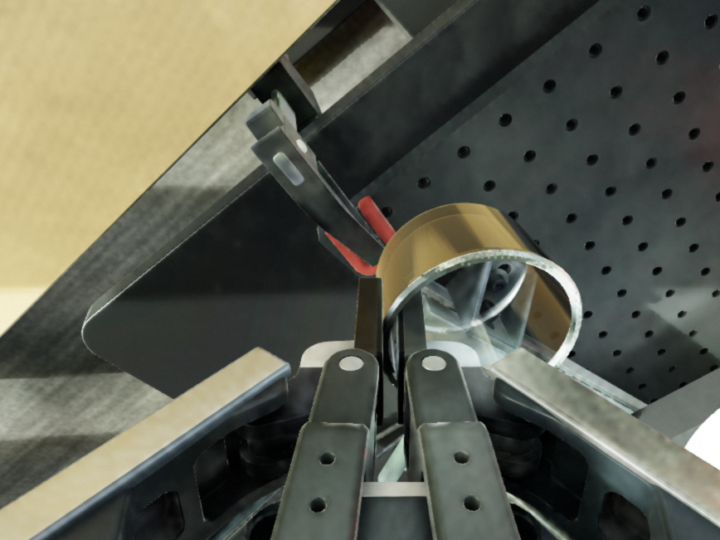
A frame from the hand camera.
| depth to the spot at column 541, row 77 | 25.4 cm |
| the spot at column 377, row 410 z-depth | 13.2 cm |
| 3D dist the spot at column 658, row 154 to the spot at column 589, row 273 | 7.9 cm |
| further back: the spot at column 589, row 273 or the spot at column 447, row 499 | the spot at column 589, row 273 |
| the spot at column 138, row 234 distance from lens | 114.3 cm |
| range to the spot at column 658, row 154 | 28.7 cm |
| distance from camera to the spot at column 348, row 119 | 26.8 cm |
